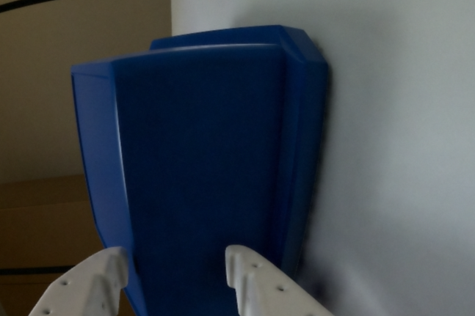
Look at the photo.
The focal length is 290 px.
Tell me whether the surface at (239,23) is left or right of the end effector. -> Right
Please say distance from gripper finger tip until the surface at (269,187). In mm, please. -> About 35 millimeters
Looking through the gripper camera, what's the vertical distance between the gripper's aim line and the surface at (239,23) (mm)? -> Up 79 millimeters
depth from camera for the surface at (239,23)
In mm, please. -> About 130 millimeters
